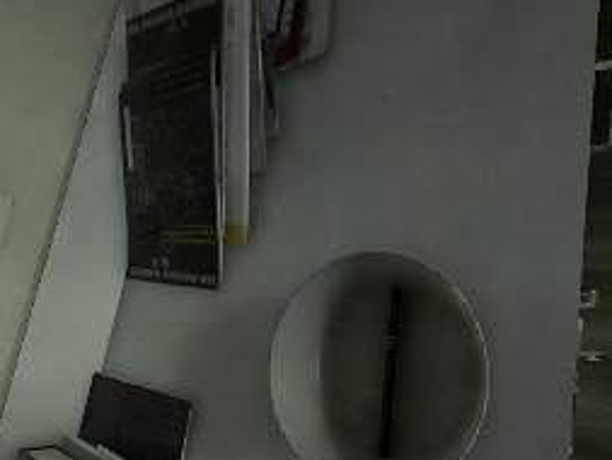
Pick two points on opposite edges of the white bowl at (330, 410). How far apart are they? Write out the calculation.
True size ≈ 16.9 cm
Opposite edges: (269, 374), (488, 374)
Size in the image = 488 - 269 = 219 px
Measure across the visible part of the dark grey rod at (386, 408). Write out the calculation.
True size ≈ 8.3 cm
Opposite edges: (383, 457), (391, 348)
Size in the image = √((391 - 383)² + (457 - 348)²) = 109 px
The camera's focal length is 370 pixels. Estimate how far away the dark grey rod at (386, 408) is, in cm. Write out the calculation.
Distance = focal length · true size / size in the image = 370 · 8.3 / 109 = 28.2 cm
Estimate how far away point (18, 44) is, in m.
0.445
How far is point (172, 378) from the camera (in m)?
0.454
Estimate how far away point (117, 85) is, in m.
0.527
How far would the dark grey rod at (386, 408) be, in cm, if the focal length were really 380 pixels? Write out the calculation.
Distance = focal length · true size / size in the image = 380 · 8.3 / 109 = 28.9 cm
